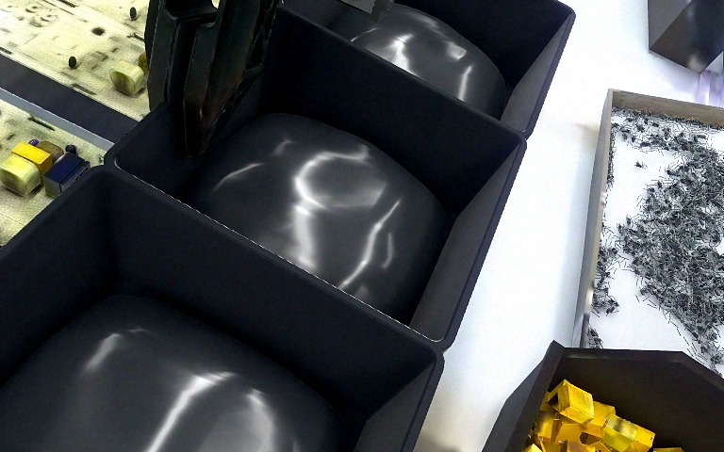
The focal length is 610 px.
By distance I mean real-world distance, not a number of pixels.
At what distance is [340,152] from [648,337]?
1.005ft

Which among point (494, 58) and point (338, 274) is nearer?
point (338, 274)

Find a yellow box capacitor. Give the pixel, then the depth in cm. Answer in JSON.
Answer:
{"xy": [574, 405], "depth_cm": 33.3}

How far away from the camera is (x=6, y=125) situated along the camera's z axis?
13.78 inches

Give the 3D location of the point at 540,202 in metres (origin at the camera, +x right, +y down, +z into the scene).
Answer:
(0.153, -0.020, 0.522)

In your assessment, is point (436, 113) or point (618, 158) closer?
point (436, 113)

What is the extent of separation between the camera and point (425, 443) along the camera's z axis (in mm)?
371

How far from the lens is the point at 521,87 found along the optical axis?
1.108 ft

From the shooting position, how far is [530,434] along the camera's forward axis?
1.148 ft

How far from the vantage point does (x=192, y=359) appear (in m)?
0.187

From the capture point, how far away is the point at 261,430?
182 millimetres

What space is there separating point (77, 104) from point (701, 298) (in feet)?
1.608

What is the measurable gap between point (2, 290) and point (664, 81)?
71.2 cm

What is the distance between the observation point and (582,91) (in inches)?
25.08

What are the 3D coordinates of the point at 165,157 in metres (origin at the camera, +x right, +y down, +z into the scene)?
(-0.072, -0.025, 0.224)

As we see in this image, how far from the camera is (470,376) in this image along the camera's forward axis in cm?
40.6

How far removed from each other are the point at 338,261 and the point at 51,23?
1.013ft

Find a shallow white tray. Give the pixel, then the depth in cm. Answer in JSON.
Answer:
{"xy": [637, 330], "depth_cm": 44.5}
